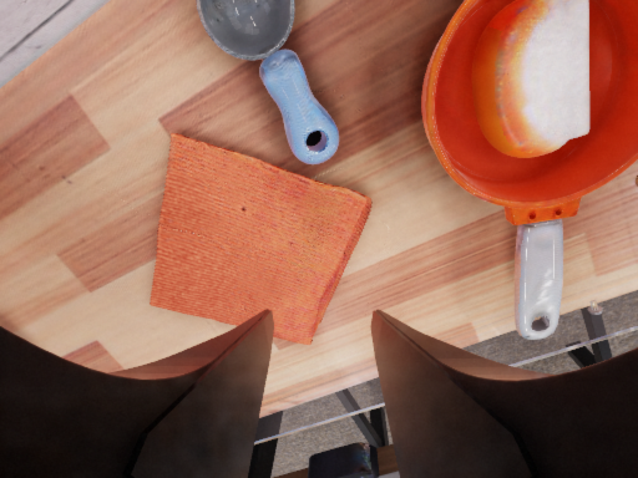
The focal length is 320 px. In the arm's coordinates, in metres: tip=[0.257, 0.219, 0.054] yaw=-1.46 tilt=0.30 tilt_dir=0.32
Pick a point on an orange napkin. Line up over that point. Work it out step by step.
Orange napkin: at (232, 212)
Spot straight below the gripper: (327, 264)
Offset right in the picture ≈ -0.050 m
Offset up in the picture ≈ 0.028 m
Picture right, in the arm's axes = (cos(yaw), sin(yaw)) = (cos(-1.46), sin(-1.46)) = (0.111, -0.994)
Picture up, in the arm's axes = (-sin(yaw), cos(yaw)) = (0.994, 0.111)
Move = offset right × picture right + offset up × picture up = -0.050 × (0.111, -0.994) + 0.028 × (0.994, 0.111) = (0.022, 0.053) m
Target = tip + move = (0.257, 0.219) + (0.022, 0.053) = (0.279, 0.272) m
Distance to move = √(0.022² + 0.053²) = 0.057 m
Already lined up (within 0.02 m)? 0.057 ≥ 0.02, so no
